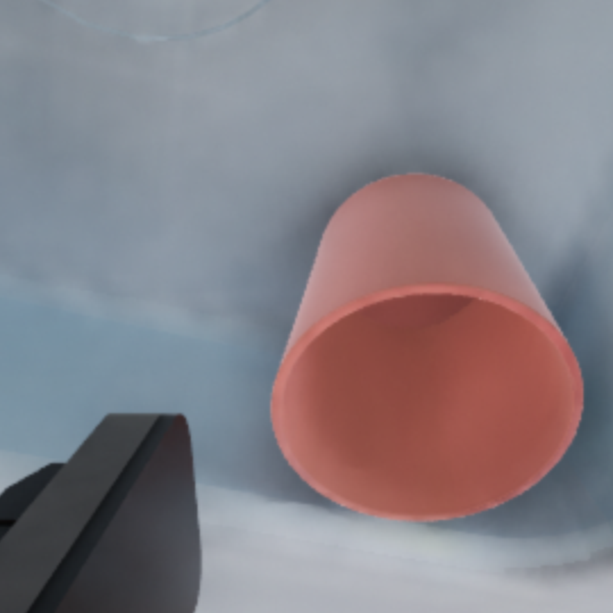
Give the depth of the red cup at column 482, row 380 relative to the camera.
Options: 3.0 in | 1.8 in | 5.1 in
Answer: 5.1 in
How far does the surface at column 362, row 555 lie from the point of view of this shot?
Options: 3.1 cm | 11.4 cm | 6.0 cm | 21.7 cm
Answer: 11.4 cm
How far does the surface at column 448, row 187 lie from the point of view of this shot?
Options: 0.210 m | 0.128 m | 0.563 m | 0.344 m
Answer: 0.128 m
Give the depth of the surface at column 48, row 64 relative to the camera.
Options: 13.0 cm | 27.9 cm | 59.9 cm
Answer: 13.0 cm
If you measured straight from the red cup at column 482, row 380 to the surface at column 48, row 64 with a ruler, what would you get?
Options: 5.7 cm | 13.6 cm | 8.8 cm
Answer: 8.8 cm
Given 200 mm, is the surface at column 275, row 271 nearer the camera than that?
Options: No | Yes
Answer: Yes
